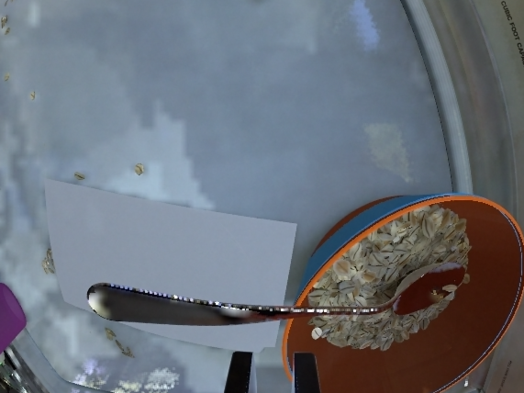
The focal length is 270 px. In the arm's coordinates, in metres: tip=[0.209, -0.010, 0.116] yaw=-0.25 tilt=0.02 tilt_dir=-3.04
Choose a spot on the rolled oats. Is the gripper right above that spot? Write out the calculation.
Rolled oats: at (333, 335)
Where the gripper would land: (280, 282)
Offset right in the image: about 0.029 m
Offset up in the image: about -0.027 m
Image right, in the arm's axes = (cos(yaw), sin(yaw)) = (cos(-0.25), sin(-0.25)) = (0.969, -0.247)
Image up, in the arm's axes = (-sin(yaw), cos(yaw)) = (0.247, 0.969)
Move = offset right * image right + offset up * image up = 0.029 * (0.969, -0.247) + (-0.027) * (0.247, 0.969) = (0.021, -0.033) m
New position = tip + move = (0.209, -0.010) + (0.021, -0.033) = (0.230, -0.043) m
Distance to move = sqrt(0.021^2 + (-0.033)^2) = 0.039 m
Lined up (within 0.02 m)? 0.039 >= 0.02, so no
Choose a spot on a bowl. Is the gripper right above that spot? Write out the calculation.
Bowl: at (362, 223)
Where the gripper would land: (280, 282)
Offset right in the image: about 0.029 m
Offset up in the image: about 0.048 m
Image right, in the arm's axes = (cos(yaw), sin(yaw)) = (cos(-0.25), sin(-0.25)) = (0.969, -0.247)
Image up, in the arm's axes = (-sin(yaw), cos(yaw)) = (0.247, 0.969)
Move = offset right * image right + offset up * image up = 0.029 * (0.969, -0.247) + 0.048 * (0.247, 0.969) = (0.040, 0.039) m
New position = tip + move = (0.209, -0.010) + (0.040, 0.039) = (0.249, 0.029) m
Distance to move = sqrt(0.040^2 + 0.039^2) = 0.056 m
Lined up (within 0.02 m)? 0.056 >= 0.02, so no
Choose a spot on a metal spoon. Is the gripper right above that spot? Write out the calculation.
Metal spoon: at (414, 298)
Where the gripper would land: (280, 282)
Offset right in the image: about 0.072 m
Offset up in the image: about -0.006 m
Image right, in the arm's axes = (cos(yaw), sin(yaw)) = (cos(-0.25), sin(-0.25)) = (0.969, -0.247)
Image up, in the arm's axes = (-sin(yaw), cos(yaw)) = (0.247, 0.969)
Move = offset right * image right + offset up * image up = 0.072 * (0.969, -0.247) + (-0.006) * (0.247, 0.969) = (0.068, -0.024) m
New position = tip + move = (0.209, -0.010) + (0.068, -0.024) = (0.277, -0.034) m
Distance to move = sqrt(0.068^2 + (-0.024)^2) = 0.072 m
Lined up (within 0.02 m)? 0.072 >= 0.02, so no
